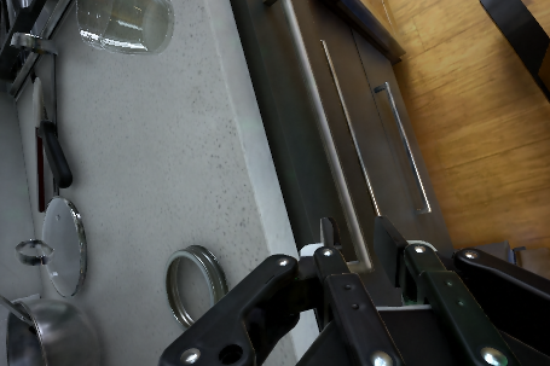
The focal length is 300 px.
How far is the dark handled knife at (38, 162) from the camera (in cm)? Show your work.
True size ≈ 24.9 cm
Endpoints: (38, 77), (38, 211)
Apparent size = 211 − 77 = 134 px
Depth = focal length × true size / apparent size = 300 × 24.9 / 134 = 55.7 cm
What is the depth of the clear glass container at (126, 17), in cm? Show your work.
True size ≈ 9.7 cm
Endpoints: (77, 17), (174, 17)
Apparent size = 174 − 77 = 97 px
Depth = focal length × true size / apparent size = 300 × 9.7 / 97 = 30.0 cm
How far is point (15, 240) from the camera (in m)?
0.585
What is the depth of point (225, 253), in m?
0.288
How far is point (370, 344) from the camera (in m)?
0.071
